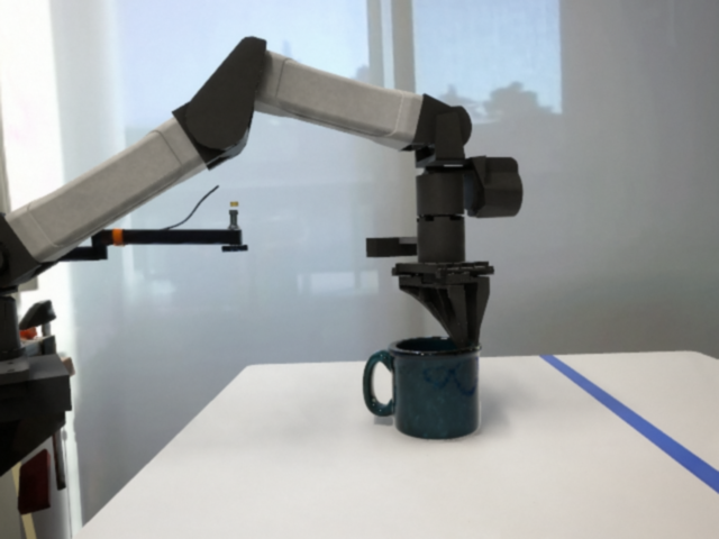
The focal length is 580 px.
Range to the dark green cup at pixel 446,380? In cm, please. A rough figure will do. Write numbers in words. sixty centimetres
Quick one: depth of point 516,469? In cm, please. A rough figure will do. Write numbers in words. fifty-two centimetres
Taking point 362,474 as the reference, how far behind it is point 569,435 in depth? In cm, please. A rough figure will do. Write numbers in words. eight centimetres
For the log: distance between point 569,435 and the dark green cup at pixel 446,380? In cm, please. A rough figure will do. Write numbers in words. fourteen centimetres
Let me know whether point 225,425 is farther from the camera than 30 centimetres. yep
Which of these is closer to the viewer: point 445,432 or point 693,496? point 693,496
